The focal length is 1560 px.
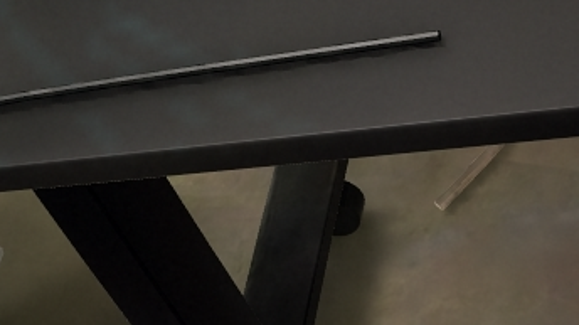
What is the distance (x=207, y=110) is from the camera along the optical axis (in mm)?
594

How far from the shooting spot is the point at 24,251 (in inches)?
66.74

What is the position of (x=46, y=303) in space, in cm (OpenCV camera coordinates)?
(-25.5, 14.9, 163.1)

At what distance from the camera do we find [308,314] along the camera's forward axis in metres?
1.386

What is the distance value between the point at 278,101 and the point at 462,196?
0.955 meters

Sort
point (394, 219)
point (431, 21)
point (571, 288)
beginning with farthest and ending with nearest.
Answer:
point (394, 219) > point (571, 288) > point (431, 21)

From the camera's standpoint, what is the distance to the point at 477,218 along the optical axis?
149.7 cm

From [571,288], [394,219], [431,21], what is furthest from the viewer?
[394,219]

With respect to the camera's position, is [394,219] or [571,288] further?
[394,219]

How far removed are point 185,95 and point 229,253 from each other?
0.986 metres

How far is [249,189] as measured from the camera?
163.1 cm

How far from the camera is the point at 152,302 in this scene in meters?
1.144

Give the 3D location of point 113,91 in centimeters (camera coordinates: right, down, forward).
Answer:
(-7.0, -2.8, 62.2)

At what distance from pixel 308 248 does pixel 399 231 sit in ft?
0.418

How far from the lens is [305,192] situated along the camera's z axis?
147.7 centimetres

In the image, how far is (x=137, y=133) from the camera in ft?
1.971

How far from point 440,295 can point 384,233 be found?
0.334ft

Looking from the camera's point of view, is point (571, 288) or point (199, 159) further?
point (571, 288)

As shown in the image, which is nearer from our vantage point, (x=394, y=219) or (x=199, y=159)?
(x=199, y=159)

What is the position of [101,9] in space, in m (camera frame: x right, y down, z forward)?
(-0.080, -0.065, 0.661)

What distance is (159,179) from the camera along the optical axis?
1140 mm

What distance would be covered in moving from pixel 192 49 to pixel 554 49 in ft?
0.491

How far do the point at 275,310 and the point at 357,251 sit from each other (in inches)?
6.15
